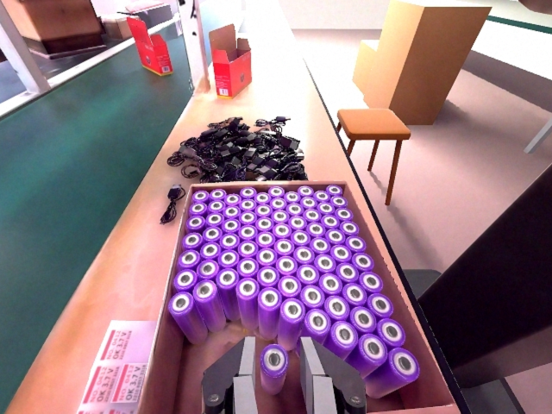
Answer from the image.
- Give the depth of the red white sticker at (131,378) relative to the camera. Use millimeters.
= 191
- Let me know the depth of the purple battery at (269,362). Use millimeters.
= 149
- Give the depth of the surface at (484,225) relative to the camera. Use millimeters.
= 1362
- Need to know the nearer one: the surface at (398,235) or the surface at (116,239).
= surface at (116,239)
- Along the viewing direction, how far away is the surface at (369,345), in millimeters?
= 159
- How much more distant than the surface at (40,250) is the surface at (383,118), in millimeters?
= 990
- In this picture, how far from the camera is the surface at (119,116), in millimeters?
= 554
